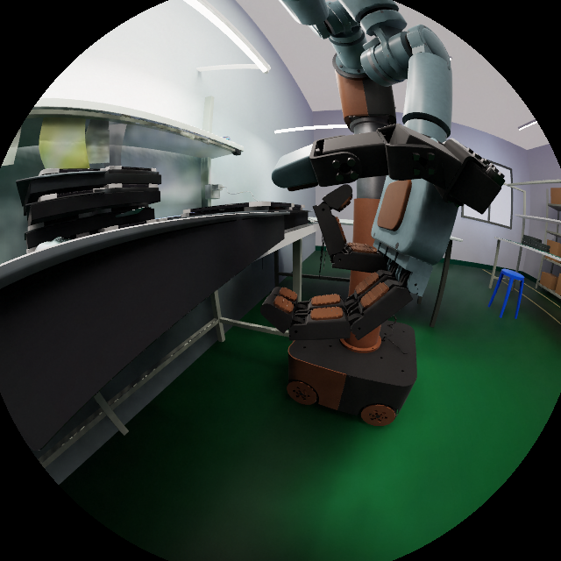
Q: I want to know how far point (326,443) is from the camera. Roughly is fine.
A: 0.61m.
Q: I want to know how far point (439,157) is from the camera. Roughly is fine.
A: 0.06m.
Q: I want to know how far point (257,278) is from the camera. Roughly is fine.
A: 1.81m.
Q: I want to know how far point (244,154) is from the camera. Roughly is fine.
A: 1.35m.
